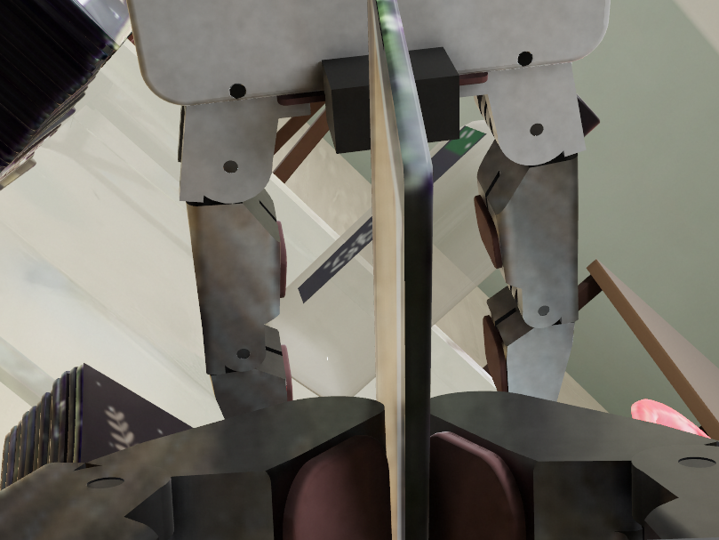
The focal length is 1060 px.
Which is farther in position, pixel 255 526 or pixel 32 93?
pixel 32 93

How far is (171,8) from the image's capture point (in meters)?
0.326

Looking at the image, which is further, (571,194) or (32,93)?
(32,93)

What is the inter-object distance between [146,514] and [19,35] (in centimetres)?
36.2

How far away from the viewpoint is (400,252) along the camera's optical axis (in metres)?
0.148

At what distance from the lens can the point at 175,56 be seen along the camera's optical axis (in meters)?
0.334

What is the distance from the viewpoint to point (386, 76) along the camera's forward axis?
0.168 metres

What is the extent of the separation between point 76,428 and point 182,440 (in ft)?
0.689

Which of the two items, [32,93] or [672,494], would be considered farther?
[32,93]

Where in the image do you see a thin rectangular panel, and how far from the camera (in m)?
(401, 339), 0.155 m

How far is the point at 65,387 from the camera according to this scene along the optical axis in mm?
390

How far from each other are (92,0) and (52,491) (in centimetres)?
37.2

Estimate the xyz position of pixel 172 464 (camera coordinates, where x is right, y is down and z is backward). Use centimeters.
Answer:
(-2.7, 2.9, -15.6)

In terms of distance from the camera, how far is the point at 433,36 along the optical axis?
34.3 centimetres

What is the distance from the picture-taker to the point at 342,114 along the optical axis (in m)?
0.328

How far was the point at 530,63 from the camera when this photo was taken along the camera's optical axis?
1.161 feet

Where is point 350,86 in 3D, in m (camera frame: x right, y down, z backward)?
(-0.003, -0.056, -0.324)

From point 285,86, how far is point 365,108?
0.106 ft
